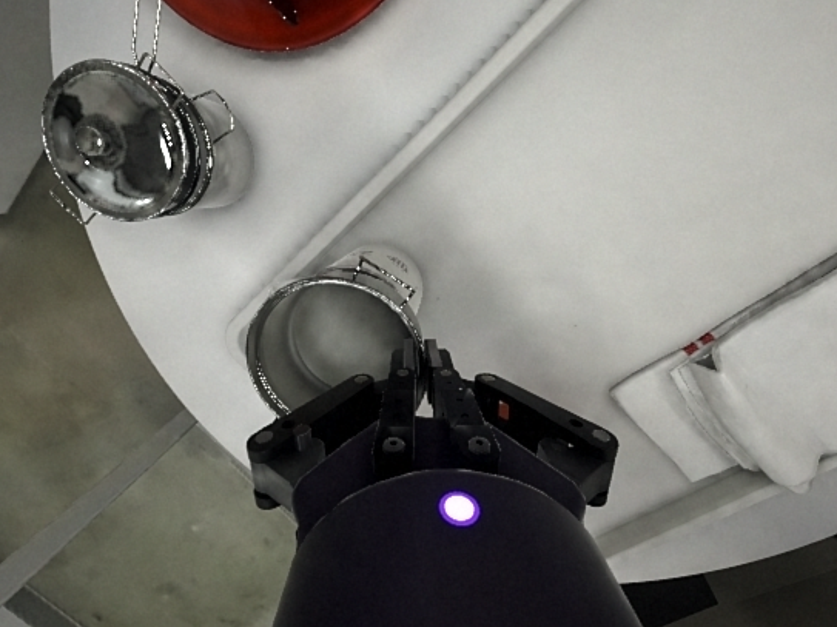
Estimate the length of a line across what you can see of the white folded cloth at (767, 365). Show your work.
Real size ≈ 14.4 cm
Edge pixels: (736, 312), (821, 457)
Apparent size = √((821 − 736)² + (457 − 312)²) = 168 px
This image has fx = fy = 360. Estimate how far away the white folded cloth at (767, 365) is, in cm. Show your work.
Depth = focal length × real size ÷ apparent size = 360 × 14.4 ÷ 168 = 30.9 cm
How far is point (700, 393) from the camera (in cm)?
31.2
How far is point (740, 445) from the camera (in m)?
0.311
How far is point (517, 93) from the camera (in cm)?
27.4
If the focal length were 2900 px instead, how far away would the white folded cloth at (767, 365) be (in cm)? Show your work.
Depth = focal length × real size ÷ apparent size = 2900 × 14.4 ÷ 168 = 248.6 cm
